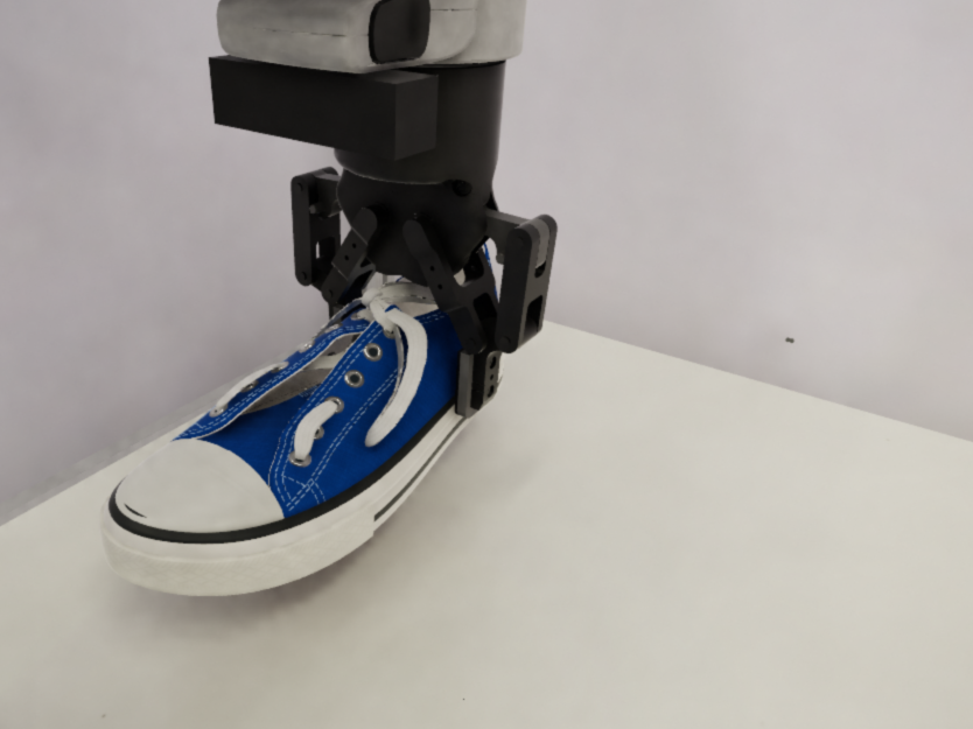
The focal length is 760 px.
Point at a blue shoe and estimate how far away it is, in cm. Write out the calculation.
Location: (385, 376)
Edge pixels: (238, 383), (356, 548)
Apparent size = √((356 − 238)² + (548 − 383)²) = 203 px
Physical size ≈ 8.7 cm
Distance = focal length × physical size ÷ apparent size = 760 × 8.7 ÷ 203 = 32.6 cm
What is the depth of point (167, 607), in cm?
34.2
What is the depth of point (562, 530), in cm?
39.6
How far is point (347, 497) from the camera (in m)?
0.310
